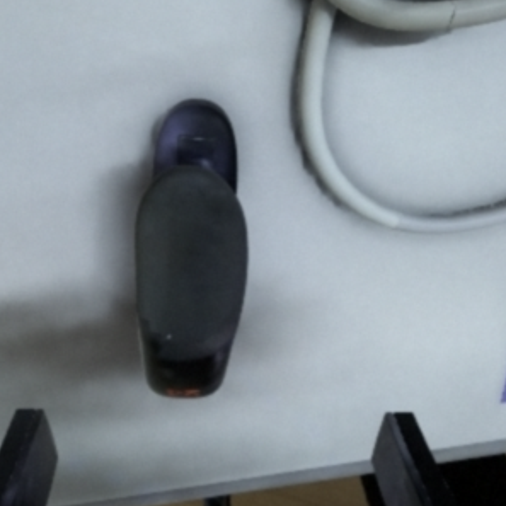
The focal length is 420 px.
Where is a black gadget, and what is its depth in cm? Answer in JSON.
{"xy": [178, 256], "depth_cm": 13.0}
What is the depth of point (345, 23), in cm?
15.1
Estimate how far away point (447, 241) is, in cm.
20.0
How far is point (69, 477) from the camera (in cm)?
29.8
